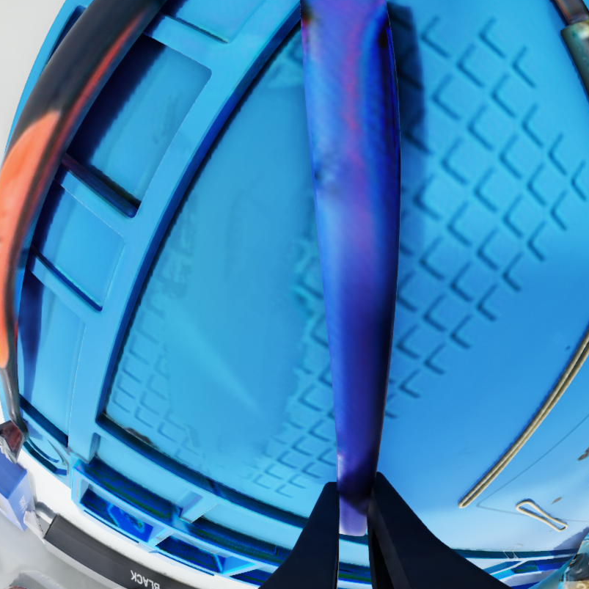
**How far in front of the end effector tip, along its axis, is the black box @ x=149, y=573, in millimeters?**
37

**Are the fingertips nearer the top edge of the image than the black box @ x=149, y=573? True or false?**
true

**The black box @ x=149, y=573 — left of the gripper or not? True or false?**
true

